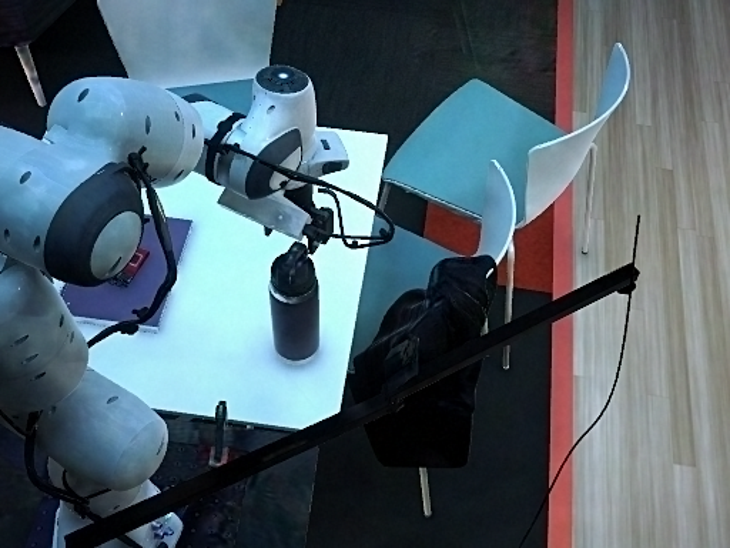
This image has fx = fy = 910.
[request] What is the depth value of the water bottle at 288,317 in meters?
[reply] Maybe 1.57 meters.
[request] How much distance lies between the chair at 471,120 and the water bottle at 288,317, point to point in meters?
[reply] Roughly 1.11 meters in a straight line.
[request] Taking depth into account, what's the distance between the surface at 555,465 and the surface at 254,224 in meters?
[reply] About 1.06 meters.
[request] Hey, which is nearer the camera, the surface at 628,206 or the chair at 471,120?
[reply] Should be the chair at 471,120.
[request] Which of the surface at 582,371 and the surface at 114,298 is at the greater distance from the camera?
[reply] The surface at 582,371, it's more distant.
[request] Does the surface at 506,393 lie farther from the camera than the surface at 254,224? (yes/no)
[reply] yes
